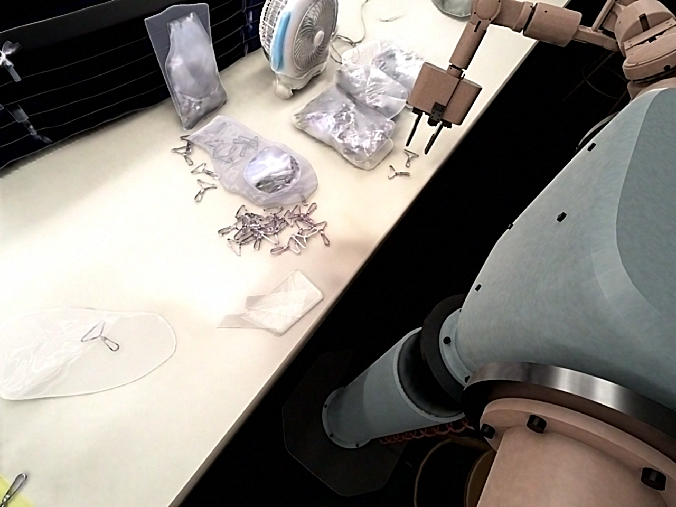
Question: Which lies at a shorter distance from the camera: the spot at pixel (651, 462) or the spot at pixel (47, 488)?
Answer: the spot at pixel (651, 462)

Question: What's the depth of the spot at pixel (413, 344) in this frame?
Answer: 64.6 cm

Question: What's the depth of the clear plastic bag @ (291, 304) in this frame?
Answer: 76.2 cm

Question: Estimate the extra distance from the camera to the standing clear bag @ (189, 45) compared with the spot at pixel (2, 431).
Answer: 28.1 cm

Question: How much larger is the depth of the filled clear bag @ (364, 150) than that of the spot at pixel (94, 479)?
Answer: 39.4 cm

